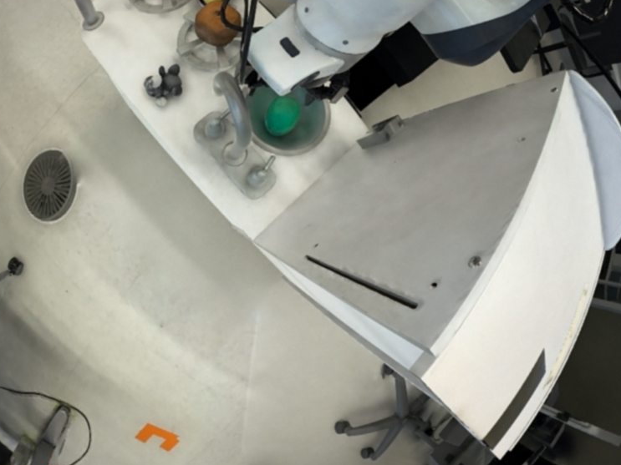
Can you tell if the green plushy at x=283, y=116 is closer to the camera than the white panel at x=607, y=170?
A: No B: Yes
A
How much depth separates pixel x=366, y=257 from the tap knob at x=257, y=179?
A: 20.9 centimeters B: 11.3 centimeters
A
What is the distance between the white panel at x=607, y=170 and the small grey plushy at x=154, y=83, measured point to point?
A: 59.7 centimeters B: 124.9 centimeters C: 261.3 centimeters
A
what is distance of the small grey plushy at x=154, y=83 to the camera
A: 18.7 centimeters B: 33.5 centimeters
B
